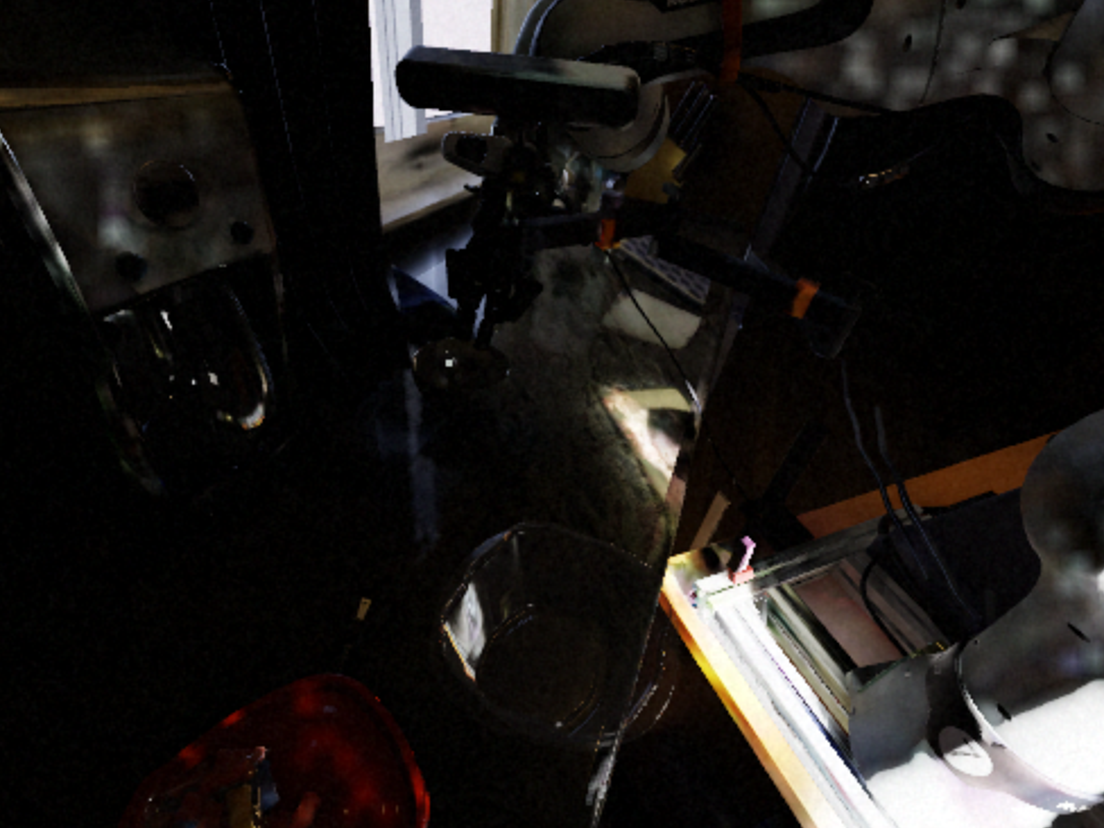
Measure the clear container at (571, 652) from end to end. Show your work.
Actual size ~ 17.4 cm
Opposite edges: (440, 597), (676, 679)
Size in the image = sqrt((676 - 440)**2 + (679 - 597)**2) = 250 px
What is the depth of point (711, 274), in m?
0.464
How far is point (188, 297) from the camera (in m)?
0.397
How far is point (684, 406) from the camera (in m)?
0.741
